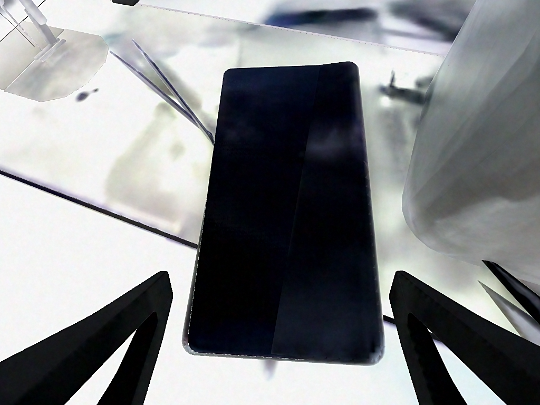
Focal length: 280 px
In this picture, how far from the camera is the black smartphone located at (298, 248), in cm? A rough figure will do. 13
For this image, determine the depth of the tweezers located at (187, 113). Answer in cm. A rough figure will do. 18
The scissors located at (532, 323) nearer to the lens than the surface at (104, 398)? no
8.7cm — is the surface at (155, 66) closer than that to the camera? no
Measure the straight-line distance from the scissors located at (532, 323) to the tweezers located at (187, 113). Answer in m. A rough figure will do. 0.20
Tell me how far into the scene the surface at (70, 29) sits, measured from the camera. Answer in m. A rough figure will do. 0.24
